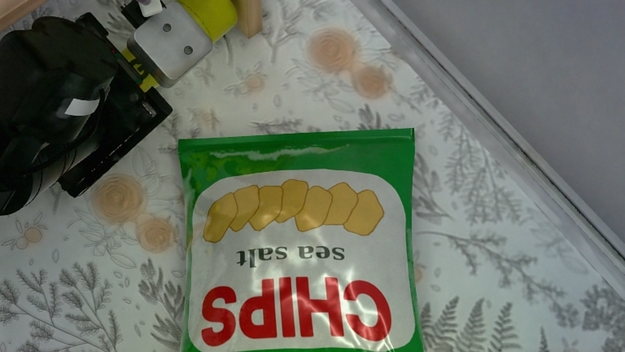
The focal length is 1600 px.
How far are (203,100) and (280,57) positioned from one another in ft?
0.227

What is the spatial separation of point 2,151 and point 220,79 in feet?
1.010

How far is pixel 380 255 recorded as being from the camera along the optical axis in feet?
3.444

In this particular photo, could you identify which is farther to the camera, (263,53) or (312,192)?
(263,53)

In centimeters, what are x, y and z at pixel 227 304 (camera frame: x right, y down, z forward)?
(-5.5, 8.4, 104.2)

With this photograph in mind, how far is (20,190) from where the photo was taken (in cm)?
96.6

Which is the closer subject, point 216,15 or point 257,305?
point 257,305

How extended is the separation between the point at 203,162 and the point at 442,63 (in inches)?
8.64

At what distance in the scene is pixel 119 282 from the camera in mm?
1130

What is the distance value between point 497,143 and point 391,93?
0.089 meters

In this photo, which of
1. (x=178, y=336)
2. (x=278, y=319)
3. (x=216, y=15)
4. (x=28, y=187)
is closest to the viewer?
(x=28, y=187)

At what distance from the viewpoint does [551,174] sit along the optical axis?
1.194 metres

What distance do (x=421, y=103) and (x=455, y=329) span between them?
0.184 meters

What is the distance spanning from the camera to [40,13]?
1.236 meters

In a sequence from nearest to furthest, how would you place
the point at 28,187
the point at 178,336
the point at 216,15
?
1. the point at 28,187
2. the point at 178,336
3. the point at 216,15

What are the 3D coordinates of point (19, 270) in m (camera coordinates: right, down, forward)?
(-0.208, 0.067, 1.133)

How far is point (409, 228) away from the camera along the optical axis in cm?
108.7

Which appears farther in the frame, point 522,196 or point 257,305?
point 522,196

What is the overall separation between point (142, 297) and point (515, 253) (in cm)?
26.7

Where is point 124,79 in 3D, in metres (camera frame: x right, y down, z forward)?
(-0.123, -0.063, 1.044)

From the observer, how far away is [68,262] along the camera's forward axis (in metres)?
1.137

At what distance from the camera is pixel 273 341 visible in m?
1.031

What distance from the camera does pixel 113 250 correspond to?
114.2 cm
